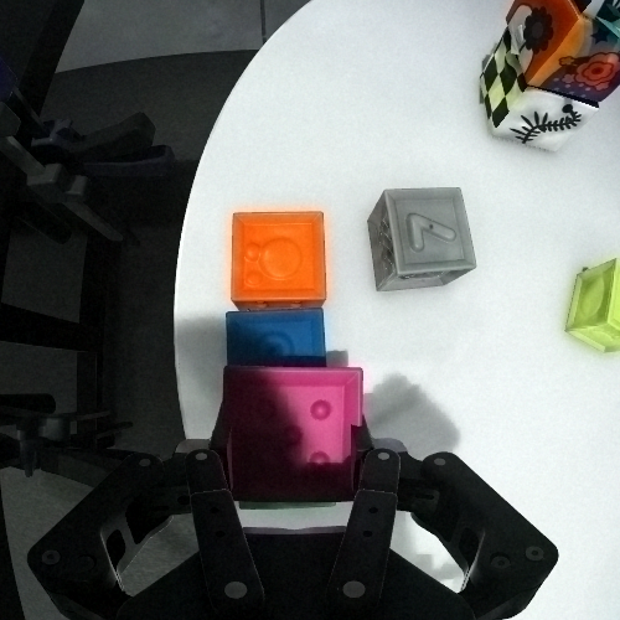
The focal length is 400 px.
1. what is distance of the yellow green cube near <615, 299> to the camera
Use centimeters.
It's roughly 23.7cm from the lens.
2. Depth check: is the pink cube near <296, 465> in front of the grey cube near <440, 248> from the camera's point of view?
Yes.
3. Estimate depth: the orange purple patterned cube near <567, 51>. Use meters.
Roughly 0.180m from the viewpoint.
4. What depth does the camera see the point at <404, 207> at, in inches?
That's 9.3in.
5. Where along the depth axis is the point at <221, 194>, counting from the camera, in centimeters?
I'd estimate 28.2cm.
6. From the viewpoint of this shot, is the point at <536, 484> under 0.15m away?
No.
